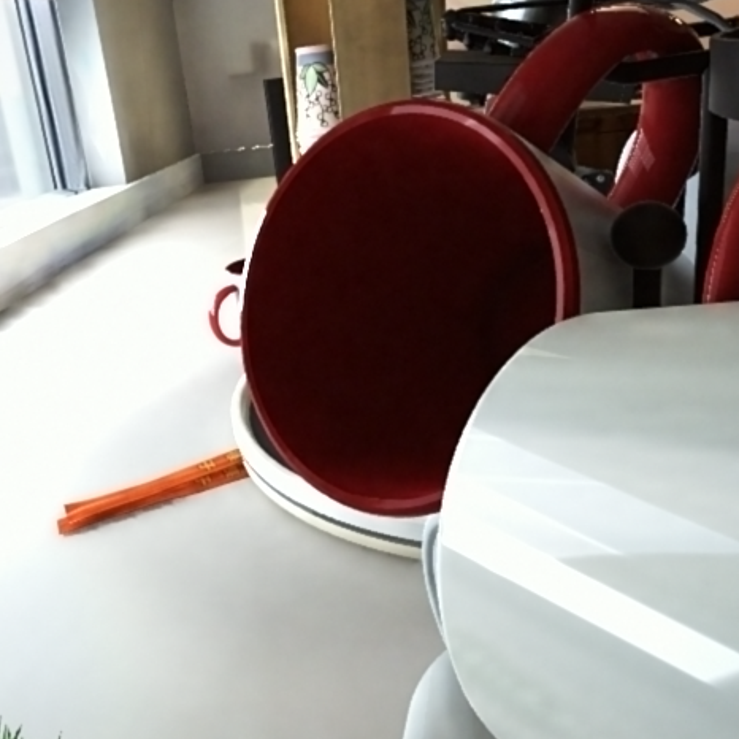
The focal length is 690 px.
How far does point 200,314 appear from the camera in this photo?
1001 millimetres

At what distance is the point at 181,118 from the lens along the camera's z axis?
2150 millimetres

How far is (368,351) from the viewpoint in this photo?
0.205m

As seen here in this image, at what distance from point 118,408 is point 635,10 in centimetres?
68.3

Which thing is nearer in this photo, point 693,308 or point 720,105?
point 693,308

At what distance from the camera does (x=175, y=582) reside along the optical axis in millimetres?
482

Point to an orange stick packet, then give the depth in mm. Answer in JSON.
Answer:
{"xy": [206, 470], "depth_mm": 594}

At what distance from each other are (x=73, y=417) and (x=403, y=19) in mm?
618

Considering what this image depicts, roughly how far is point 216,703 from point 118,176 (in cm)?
156.1

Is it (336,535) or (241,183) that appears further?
(241,183)

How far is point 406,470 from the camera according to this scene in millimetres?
172

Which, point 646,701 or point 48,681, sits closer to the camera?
point 646,701

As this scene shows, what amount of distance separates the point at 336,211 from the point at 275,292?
0.089ft

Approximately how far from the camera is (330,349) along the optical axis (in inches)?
7.62

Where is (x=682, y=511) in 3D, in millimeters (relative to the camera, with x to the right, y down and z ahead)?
(30, 13, 76)

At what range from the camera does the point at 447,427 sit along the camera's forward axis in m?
0.208

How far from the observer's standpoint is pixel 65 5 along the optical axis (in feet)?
4.942

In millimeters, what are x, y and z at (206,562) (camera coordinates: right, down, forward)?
(-118, 135, 500)
